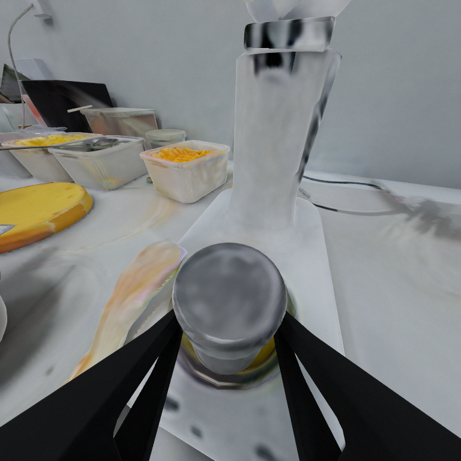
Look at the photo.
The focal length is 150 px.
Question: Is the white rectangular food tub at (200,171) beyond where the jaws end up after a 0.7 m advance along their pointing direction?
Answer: No.

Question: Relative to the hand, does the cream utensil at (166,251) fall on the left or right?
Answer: left

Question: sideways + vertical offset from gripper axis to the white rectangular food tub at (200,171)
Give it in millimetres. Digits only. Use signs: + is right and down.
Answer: [-73, -101]

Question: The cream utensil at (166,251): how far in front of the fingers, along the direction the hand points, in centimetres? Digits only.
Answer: 7.0

